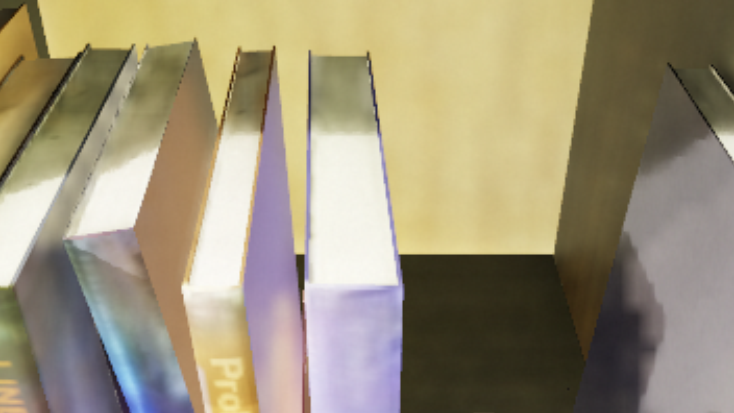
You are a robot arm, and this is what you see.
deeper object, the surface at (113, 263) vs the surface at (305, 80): The surface at (305, 80).
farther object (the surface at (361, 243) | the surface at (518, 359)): The surface at (518, 359).
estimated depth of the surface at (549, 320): 59.0 centimetres.
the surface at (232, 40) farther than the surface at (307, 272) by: 36.4 centimetres.
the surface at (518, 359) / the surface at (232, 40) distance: 27.3 centimetres.
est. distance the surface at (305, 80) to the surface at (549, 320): 22.6 centimetres.
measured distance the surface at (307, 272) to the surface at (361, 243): 2.2 centimetres.
